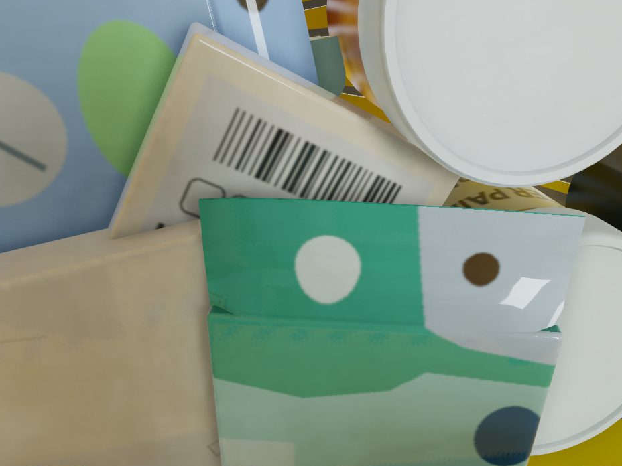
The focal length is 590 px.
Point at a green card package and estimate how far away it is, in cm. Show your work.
Position in the image: (434, 375)
Opposite edges: (210, 354), (552, 376)
Span in the image = √((552 - 210)² + (376 - 354)²) = 343 px
Physical span ≈ 6.1 cm
Distance from the camera = focal length · physical span / span in the image = 590 · 6.1 / 343 = 10.5 cm
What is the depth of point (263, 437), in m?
0.115
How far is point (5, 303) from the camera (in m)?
0.100
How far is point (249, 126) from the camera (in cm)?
10.1
